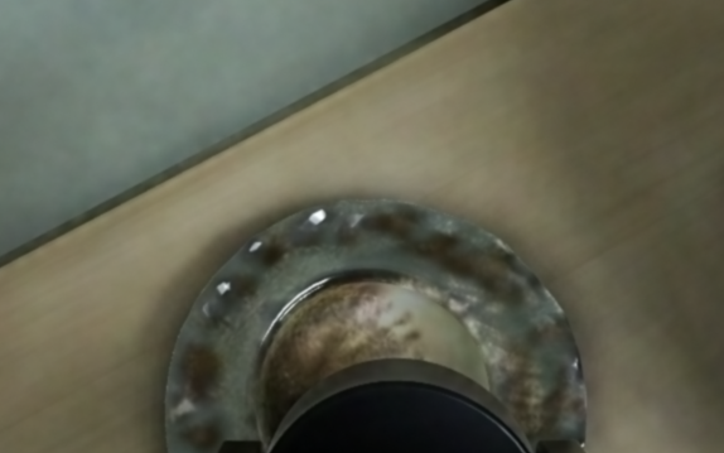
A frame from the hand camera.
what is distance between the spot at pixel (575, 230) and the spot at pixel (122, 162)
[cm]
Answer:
Roughly 11.0 centimeters in a straight line.
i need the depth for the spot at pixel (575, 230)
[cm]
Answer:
Somewhere near 25.1 centimeters.
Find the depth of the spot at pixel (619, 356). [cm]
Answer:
Depth: 23.9 centimeters.
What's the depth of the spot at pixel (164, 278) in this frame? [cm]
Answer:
Maybe 25.8 centimeters.
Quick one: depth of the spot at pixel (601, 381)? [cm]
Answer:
Estimated at 23.7 centimeters.
